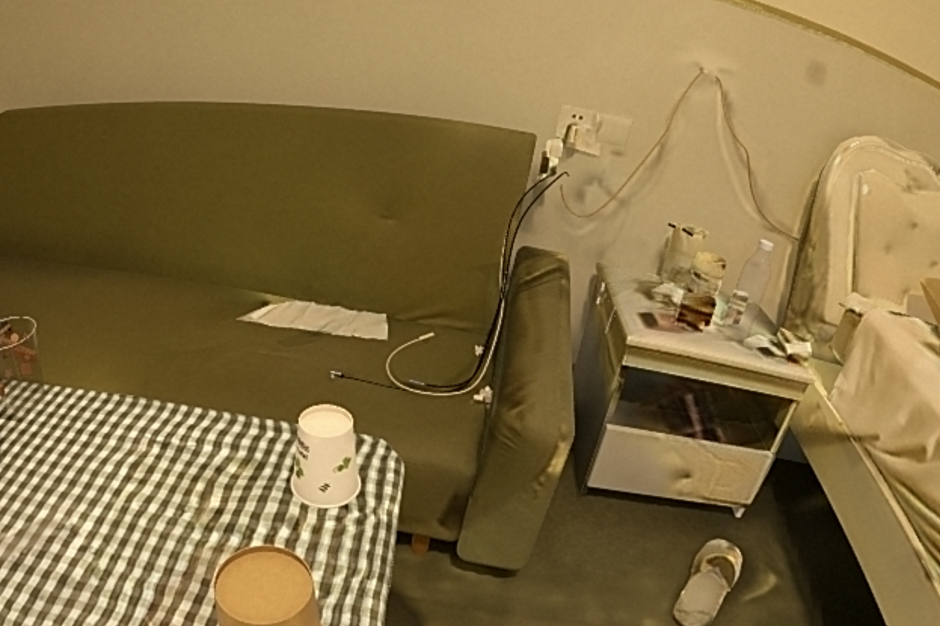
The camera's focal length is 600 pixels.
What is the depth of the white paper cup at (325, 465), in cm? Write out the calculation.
Actual span: about 10.3 cm
Edges: (325, 404), (325, 507)
Apparent span = 507 - 404 = 103 px
Distance = focal length * actual span / apparent span = 600 * 10.3 / 103 = 60.0 cm
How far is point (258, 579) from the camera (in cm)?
40.0
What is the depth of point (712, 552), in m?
1.11
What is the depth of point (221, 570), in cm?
39.8
